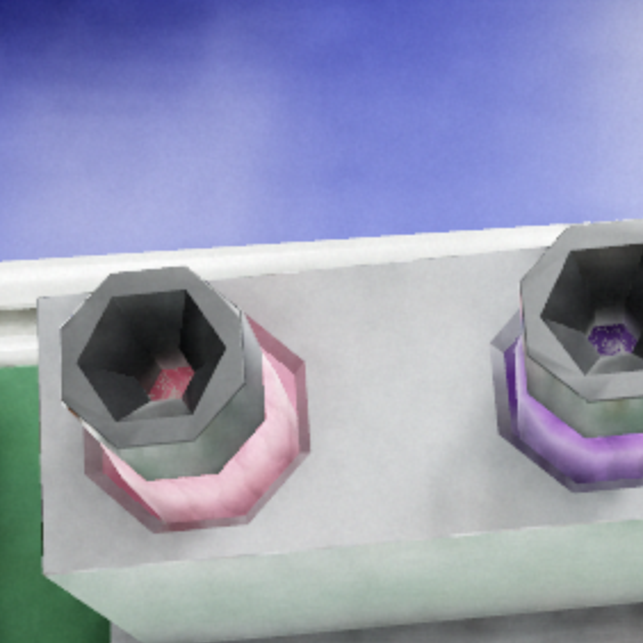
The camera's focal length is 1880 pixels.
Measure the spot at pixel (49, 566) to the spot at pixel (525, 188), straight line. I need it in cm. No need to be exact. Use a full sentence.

The distance of the spot at pixel (49, 566) from the spot at pixel (525, 188) is about 32 cm.

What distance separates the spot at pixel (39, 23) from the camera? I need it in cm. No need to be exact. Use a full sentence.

The range from the camera to the spot at pixel (39, 23) is 60 cm.

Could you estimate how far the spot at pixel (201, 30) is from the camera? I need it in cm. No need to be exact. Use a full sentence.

From the look of it, the spot at pixel (201, 30) is 59 cm from the camera.

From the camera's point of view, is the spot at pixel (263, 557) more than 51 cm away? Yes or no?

no

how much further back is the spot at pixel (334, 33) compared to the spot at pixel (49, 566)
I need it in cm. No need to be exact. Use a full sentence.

Seen from the camera, the spot at pixel (334, 33) lies further off than the spot at pixel (49, 566) by about 32 cm.

